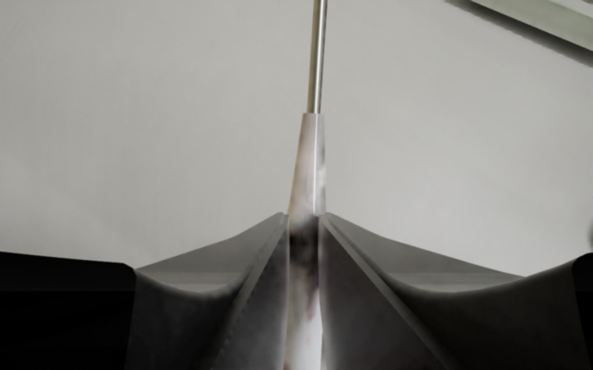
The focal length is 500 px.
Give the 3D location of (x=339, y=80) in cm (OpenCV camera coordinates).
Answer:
(3.0, -7.3, 35.1)

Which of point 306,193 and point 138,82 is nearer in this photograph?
point 306,193

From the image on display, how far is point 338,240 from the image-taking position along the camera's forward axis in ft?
0.222

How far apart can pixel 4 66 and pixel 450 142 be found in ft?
1.045

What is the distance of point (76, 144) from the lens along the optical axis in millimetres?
347

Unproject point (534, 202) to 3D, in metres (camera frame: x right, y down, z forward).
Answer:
(0.158, 0.011, 0.333)

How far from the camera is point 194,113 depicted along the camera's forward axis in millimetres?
349

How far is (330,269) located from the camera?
0.078m

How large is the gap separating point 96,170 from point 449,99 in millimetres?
247

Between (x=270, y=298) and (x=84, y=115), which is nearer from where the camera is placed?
(x=270, y=298)

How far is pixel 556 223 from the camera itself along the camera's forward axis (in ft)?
1.083

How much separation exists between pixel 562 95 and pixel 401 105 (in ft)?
0.362

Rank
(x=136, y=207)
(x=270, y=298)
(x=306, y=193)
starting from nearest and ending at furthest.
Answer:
(x=270, y=298), (x=306, y=193), (x=136, y=207)

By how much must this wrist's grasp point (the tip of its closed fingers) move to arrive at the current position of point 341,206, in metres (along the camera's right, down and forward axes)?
(0.029, 0.005, 0.227)

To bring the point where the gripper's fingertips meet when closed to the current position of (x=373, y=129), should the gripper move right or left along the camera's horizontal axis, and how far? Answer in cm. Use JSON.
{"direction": "right", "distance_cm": 5.1}

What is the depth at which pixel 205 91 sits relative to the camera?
1.153ft

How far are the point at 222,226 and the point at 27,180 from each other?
13.8 cm

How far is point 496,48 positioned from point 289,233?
300mm

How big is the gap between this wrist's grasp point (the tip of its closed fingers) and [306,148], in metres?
0.018

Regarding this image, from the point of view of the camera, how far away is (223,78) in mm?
353

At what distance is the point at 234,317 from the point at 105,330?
1.3 centimetres

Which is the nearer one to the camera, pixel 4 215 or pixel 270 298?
pixel 270 298

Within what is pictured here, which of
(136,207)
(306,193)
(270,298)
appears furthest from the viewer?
(136,207)

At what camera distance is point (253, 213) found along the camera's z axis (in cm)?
33.6

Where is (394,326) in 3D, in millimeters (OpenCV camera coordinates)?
(7, 10, 36)

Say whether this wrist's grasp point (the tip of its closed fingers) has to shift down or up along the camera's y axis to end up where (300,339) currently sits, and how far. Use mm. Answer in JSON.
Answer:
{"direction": "down", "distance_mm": 24}

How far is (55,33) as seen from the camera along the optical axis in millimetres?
361
